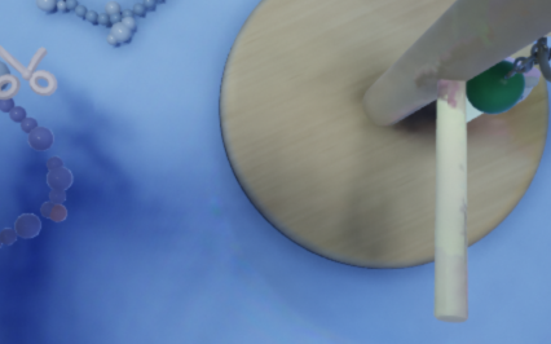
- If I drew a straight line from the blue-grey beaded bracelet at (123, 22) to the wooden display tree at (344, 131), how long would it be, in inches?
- 4.3 in.
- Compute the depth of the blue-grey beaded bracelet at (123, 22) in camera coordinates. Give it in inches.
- 10.9 in.
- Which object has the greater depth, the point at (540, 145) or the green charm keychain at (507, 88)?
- The point at (540, 145).
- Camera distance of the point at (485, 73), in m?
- 0.181 m.
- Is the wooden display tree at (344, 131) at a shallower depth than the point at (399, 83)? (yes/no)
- No.
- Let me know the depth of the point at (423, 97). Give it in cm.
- 20.7 cm.
